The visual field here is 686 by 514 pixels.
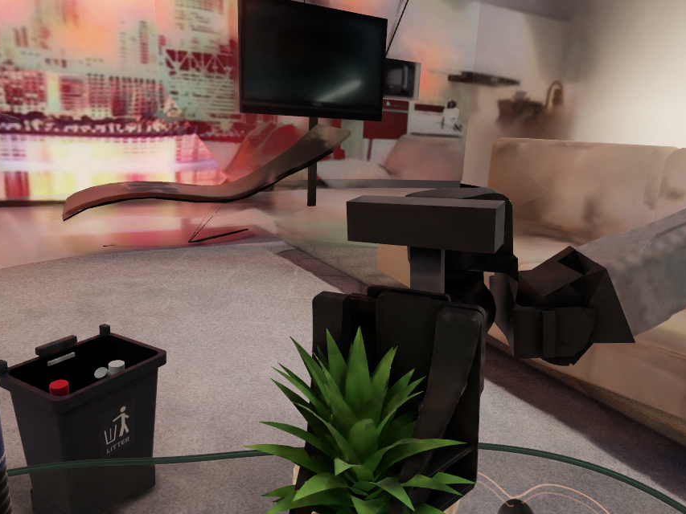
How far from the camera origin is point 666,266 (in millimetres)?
330

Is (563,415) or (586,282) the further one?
(563,415)

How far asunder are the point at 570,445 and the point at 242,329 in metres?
1.22

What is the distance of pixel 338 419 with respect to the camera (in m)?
0.24

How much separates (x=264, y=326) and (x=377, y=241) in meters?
1.79

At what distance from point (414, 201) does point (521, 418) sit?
1354mm

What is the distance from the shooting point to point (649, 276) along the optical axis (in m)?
0.33

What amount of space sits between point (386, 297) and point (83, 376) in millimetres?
1027

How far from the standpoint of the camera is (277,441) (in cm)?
131.0

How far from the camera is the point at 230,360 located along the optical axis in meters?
1.74

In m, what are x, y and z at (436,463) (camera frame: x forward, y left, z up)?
(0.258, -0.048, -0.106)

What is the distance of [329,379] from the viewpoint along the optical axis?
233 mm

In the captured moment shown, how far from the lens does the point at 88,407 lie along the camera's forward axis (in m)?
0.92

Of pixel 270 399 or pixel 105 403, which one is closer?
pixel 105 403

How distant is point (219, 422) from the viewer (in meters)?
1.38

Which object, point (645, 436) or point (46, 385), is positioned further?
point (645, 436)

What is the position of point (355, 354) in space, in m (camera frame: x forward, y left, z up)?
(0.258, -0.006, -0.050)
